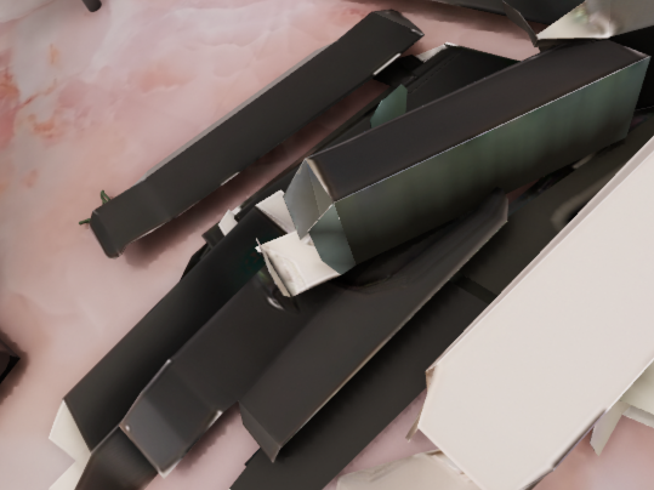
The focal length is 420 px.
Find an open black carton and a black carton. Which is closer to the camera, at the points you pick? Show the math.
Open black carton: at (375, 197), depth ~ 19.3 cm
Black carton: at (249, 124), depth ~ 28.5 cm
Comparison: 19.3 < 28.5
Closer to the camera: open black carton
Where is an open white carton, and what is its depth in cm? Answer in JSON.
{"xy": [561, 326], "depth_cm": 14.5}
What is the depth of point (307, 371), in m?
0.21
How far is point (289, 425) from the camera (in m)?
0.20
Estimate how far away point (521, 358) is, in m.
0.14
